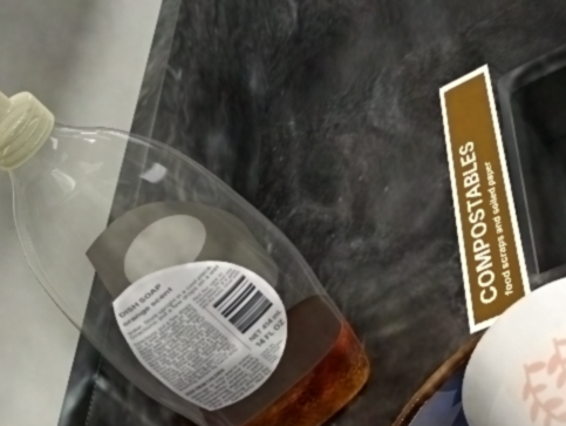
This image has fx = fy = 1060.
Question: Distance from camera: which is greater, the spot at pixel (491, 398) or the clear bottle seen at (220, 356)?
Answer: the clear bottle seen at (220, 356)

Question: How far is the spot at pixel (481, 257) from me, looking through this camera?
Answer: 523 mm

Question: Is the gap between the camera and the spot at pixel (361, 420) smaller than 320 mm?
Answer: no

